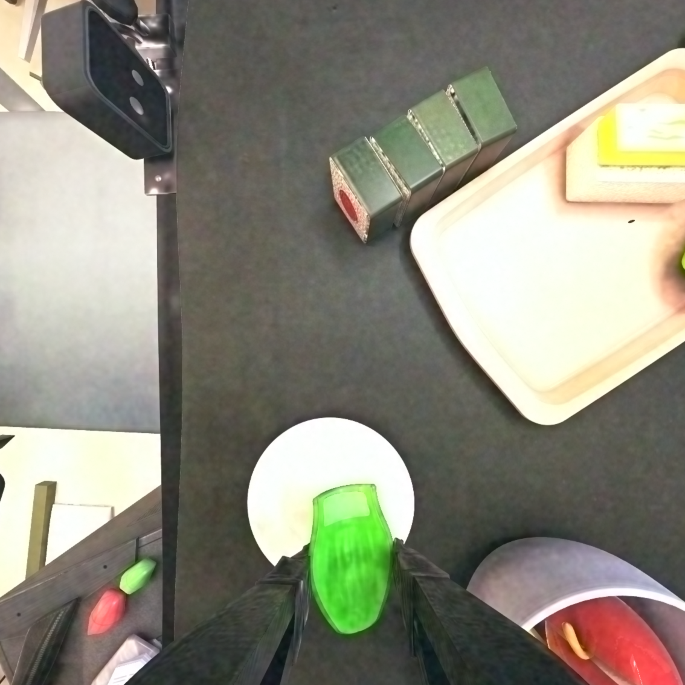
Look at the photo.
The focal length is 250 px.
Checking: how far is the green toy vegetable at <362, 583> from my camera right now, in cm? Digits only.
10.3
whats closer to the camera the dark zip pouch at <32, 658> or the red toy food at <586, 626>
red toy food
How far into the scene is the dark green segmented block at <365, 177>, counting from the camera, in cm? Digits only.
12.3
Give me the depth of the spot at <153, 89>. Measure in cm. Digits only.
15.3
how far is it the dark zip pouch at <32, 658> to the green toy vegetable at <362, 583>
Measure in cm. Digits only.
55.6
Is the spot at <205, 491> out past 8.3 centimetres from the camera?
yes
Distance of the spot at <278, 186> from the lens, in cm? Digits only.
16.5
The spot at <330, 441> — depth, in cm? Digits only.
15.3
